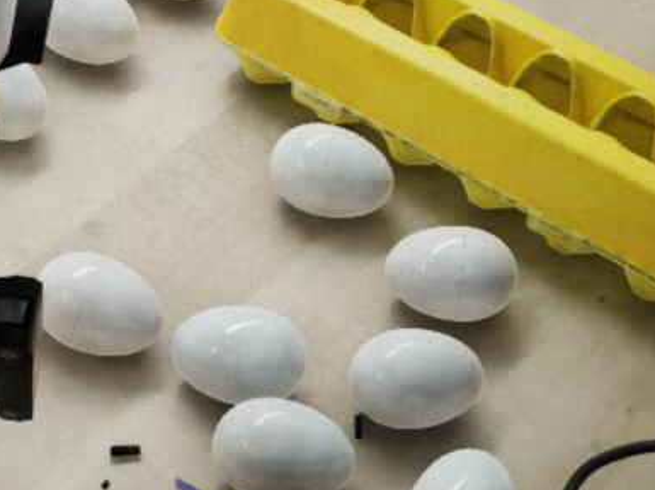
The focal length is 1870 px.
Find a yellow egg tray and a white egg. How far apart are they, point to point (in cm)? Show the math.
Yellow egg tray: at (630, 142), depth: about 96.9 cm
White egg: at (358, 181), depth: about 92.0 cm
Gap in the image plane: about 15.0 cm
Depth gap = 96.9 - 92.0 = 4.9 cm
Total distance = sqrt(gap in the image plane^2 + depth gap^2) = sqrt(15.0^2 + 4.9^2) = 15.8 cm
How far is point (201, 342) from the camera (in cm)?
84.1
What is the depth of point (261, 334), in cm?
83.6
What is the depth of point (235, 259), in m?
0.928
